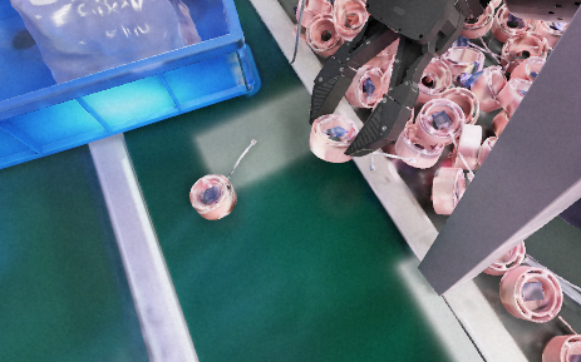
Operator: Say which is more distant from the camera: the spot at 431,19 or the pink housing at 335,128.
Robot: the pink housing at 335,128
Operator: Please tell me the depth of the pink short cylinder at 530,303 as seen from the camera.
Robot: around 392 mm
Operator: What's the distance from my viewpoint to the spot at 95,15?
Robot: around 468 mm
Operator: Which is the closer of the two, the spot at 338,54 or the spot at 476,30?
Robot: the spot at 338,54
Operator: Can you measure the pink housing at 335,128 to the pink short cylinder at 530,303?
Robot: around 282 mm
Operator: How much distance separates the camera from the spot at 324,23?
Robot: around 570 mm
Operator: Could you figure out which of the spot at 518,296 and the spot at 482,79 is farther away?
Robot: the spot at 482,79
